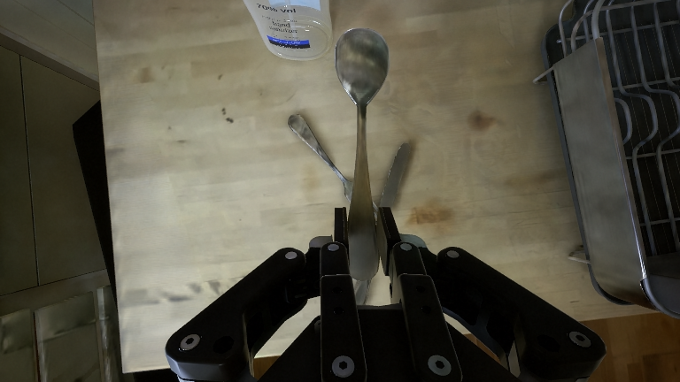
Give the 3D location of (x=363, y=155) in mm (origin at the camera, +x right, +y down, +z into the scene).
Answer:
(15, -23, 186)

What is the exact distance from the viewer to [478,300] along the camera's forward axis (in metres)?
0.124

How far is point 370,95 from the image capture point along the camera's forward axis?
0.615 ft

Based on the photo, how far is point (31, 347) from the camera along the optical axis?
2.109ft

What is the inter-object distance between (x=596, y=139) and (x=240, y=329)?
40.3 centimetres

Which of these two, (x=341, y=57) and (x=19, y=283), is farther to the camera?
(x=19, y=283)

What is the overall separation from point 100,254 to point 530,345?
111.0cm

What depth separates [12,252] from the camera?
2.139ft

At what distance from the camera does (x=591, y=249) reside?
14.04 inches

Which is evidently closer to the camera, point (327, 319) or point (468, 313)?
point (327, 319)

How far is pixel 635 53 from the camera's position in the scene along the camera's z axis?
1.322 feet

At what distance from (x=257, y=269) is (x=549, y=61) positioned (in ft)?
1.526

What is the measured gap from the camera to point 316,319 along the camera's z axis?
4.01 inches

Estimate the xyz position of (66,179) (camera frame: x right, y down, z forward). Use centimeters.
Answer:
(-73.8, -3.2, 80.1)

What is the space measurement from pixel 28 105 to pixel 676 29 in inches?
49.75

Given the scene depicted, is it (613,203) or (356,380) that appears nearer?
(356,380)

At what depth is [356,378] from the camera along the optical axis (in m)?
0.075
